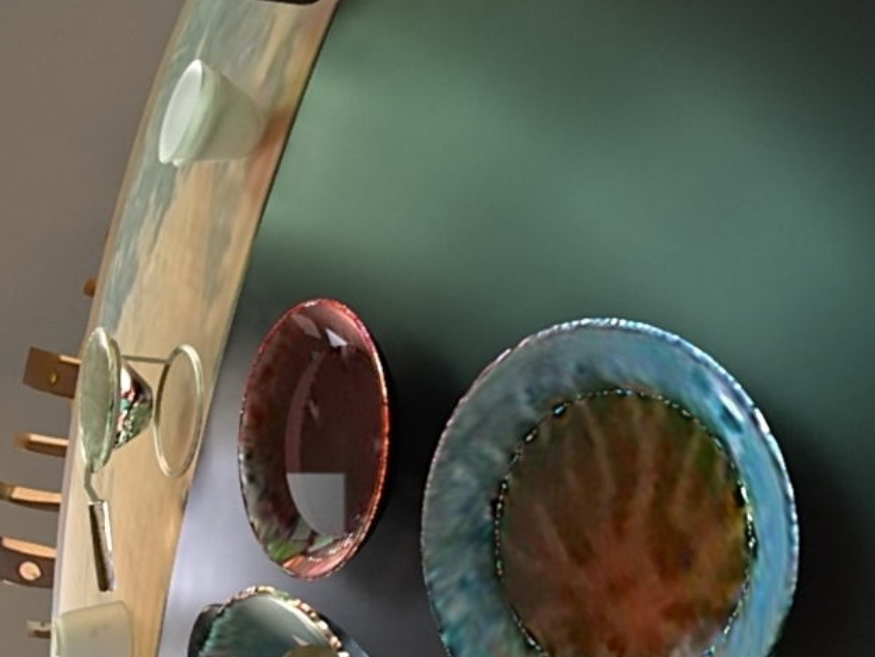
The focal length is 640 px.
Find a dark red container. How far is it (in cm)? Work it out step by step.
Pixel: (331, 424)
Edge pixels: (320, 299), (320, 578)
Size in the image = 578 − 299 = 279 px
True size ≈ 8.2 cm
Depth = focal length × true size / size in the image = 640 × 8.2 / 279 = 18.8 cm
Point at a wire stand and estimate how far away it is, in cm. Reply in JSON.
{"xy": [199, 380], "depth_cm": 31.7}
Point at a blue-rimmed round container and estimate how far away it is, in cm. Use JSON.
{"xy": [591, 434], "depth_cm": 12.8}
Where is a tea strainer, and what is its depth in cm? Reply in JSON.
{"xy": [104, 401], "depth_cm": 33.5}
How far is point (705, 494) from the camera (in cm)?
10.7
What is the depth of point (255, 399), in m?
0.220
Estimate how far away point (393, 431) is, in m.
0.162
